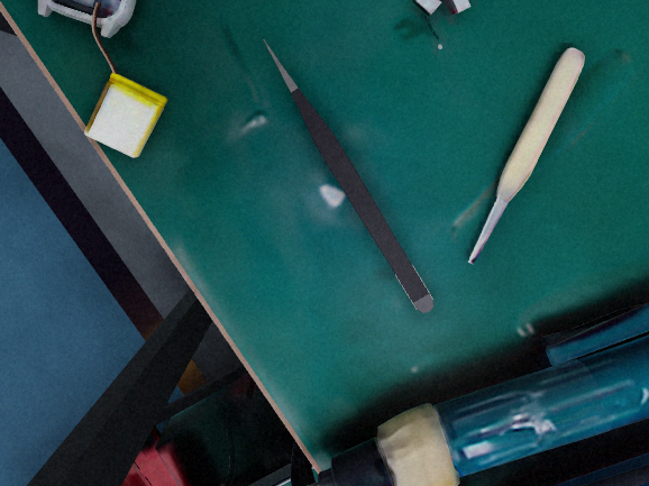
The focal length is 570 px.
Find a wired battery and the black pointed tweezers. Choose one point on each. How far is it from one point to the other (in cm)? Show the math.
Wired battery: pixel (113, 125), depth ≈ 23.4 cm
Black pointed tweezers: pixel (391, 246), depth ≈ 24.5 cm
Offset across the image ≈ 12.6 cm
Depth offset = 24.5 − 23.4 = 1.1 cm
Total distance = √(offset across the image² + depth offset²) = √(12.6² + 1.1²) = 12.6 cm
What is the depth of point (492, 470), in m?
0.270
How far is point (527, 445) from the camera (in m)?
0.230
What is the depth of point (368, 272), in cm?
25.2
